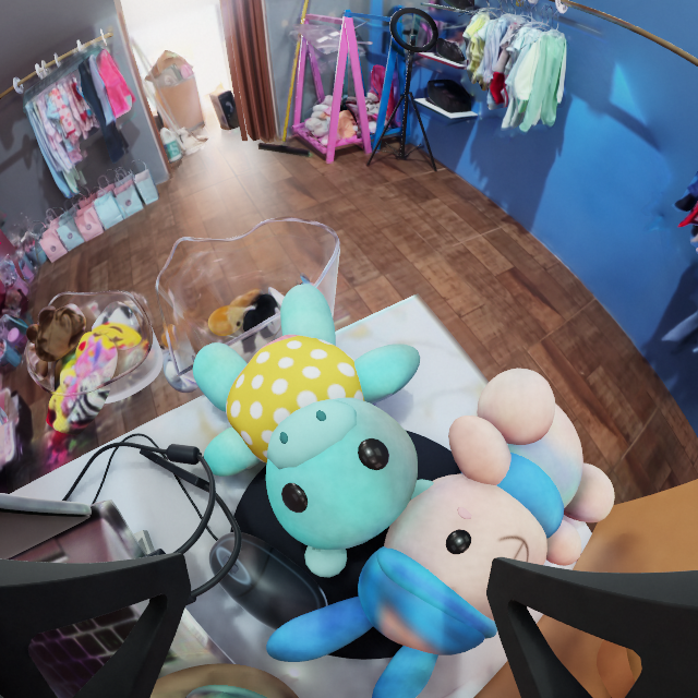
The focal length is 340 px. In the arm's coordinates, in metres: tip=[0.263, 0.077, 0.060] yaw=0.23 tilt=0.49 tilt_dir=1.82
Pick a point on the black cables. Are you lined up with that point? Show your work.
Black cables: at (188, 452)
Where the gripper would land: (345, 557)
Offset right in the image ≈ -0.110 m
Offset up in the image ≈ 0.063 m
Image right, in the arm's axes = (cos(yaw), sin(yaw)) = (cos(0.23), sin(0.23)) = (0.974, 0.228)
Image up, in the arm's axes = (-sin(yaw), cos(yaw)) = (-0.228, 0.974)
Move = offset right × image right + offset up × image up = -0.110 × (0.974, 0.228) + 0.063 × (-0.228, 0.974) = (-0.122, 0.036) m
Target = tip + move = (0.263, 0.077) + (-0.122, 0.036) = (0.141, 0.113) m
Length of the move = √((-0.122)² + 0.036²) = 0.127 m
Lined up (within 0.02 m)? 0.127 ≥ 0.02, so no
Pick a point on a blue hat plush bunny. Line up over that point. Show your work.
Blue hat plush bunny: at (430, 565)
Where the gripper would land: (345, 557)
Offset right in the image ≈ 0.042 m
Offset up in the image ≈ -0.003 m
Image right, in the arm's axes = (cos(yaw), sin(yaw)) = (cos(0.23), sin(0.23)) = (0.974, 0.228)
Image up, in the arm's axes = (-sin(yaw), cos(yaw)) = (-0.228, 0.974)
Move = offset right × image right + offset up × image up = 0.042 × (0.974, 0.228) + (-0.003) × (-0.228, 0.974) = (0.042, 0.007) m
Target = tip + move = (0.263, 0.077) + (0.042, 0.007) = (0.305, 0.084) m
Length of the move = √(0.042² + 0.007²) = 0.043 m
Lined up to begin with (within 0.02 m)? 0.043 ≥ 0.02, so no
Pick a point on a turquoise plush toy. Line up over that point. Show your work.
Turquoise plush toy: at (321, 438)
Where the gripper would land: (345, 557)
Offset right in the image ≈ -0.010 m
Offset up in the image ≈ 0.060 m
Image right, in the arm's axes = (cos(yaw), sin(yaw)) = (cos(0.23), sin(0.23)) = (0.974, 0.228)
Image up, in the arm's axes = (-sin(yaw), cos(yaw)) = (-0.228, 0.974)
Move = offset right × image right + offset up × image up = -0.010 × (0.974, 0.228) + 0.060 × (-0.228, 0.974) = (-0.023, 0.056) m
Target = tip + move = (0.263, 0.077) + (-0.023, 0.056) = (0.240, 0.133) m
Length of the move = √((-0.023)² + 0.056²) = 0.061 m
Lined up to begin with (within 0.02 m)? 0.061 ≥ 0.02, so no
